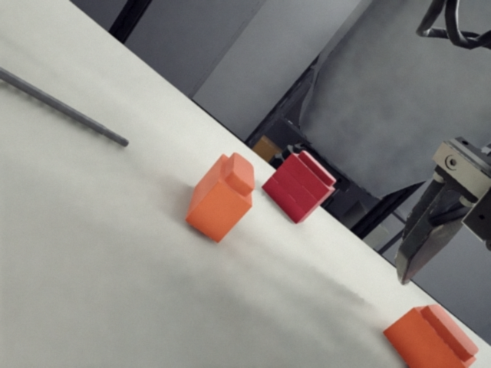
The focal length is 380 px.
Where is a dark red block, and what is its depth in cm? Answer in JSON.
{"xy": [300, 174], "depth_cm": 22.0}
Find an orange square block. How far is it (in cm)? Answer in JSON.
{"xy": [428, 330], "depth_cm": 17.3}
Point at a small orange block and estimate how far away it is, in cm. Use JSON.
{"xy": [215, 218], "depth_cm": 13.7}
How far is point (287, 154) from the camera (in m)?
0.455
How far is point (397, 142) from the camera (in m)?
0.390
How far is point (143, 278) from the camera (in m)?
0.100
